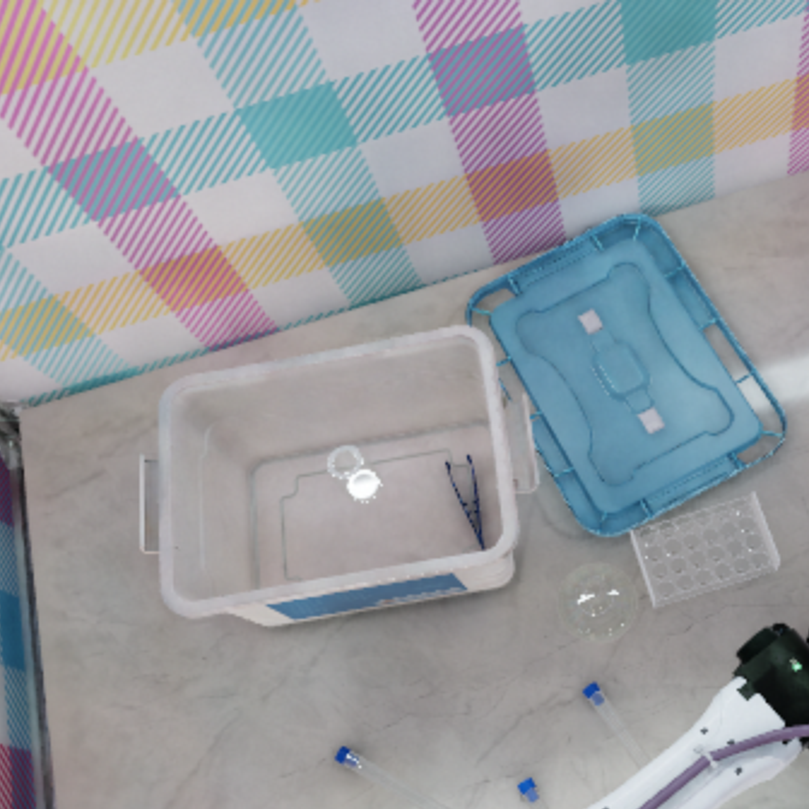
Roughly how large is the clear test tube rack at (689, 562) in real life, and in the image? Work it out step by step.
Actual span ≈ 13.2 cm
Edges: (641, 570), (768, 529)
Apparent span = √((768 - 641)² + (570 - 529)²) = 133 px
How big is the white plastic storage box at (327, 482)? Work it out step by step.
Actual span ≈ 37.7 cm
Edges: (140, 514), (534, 447)
Apparent span = √((534 - 140)² + (514 - 447)²) = 400 px
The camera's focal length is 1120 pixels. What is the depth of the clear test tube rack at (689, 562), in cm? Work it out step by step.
Depth = focal length · actual span / apparent span = 1120 · 13.2 / 133 = 111.2 cm
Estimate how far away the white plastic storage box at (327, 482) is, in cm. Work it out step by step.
Depth = focal length · actual span / apparent span = 1120 · 37.7 / 400 = 105.6 cm
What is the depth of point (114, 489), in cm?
123.5
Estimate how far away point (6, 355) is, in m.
1.212
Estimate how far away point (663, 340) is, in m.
1.214
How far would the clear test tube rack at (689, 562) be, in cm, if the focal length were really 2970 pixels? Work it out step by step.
Depth = focal length · actual span / apparent span = 2970 · 13.2 / 133 = 294.8 cm
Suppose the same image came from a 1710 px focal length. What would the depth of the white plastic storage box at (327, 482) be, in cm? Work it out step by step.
Depth = focal length · actual span / apparent span = 1710 · 37.7 / 400 = 161.2 cm
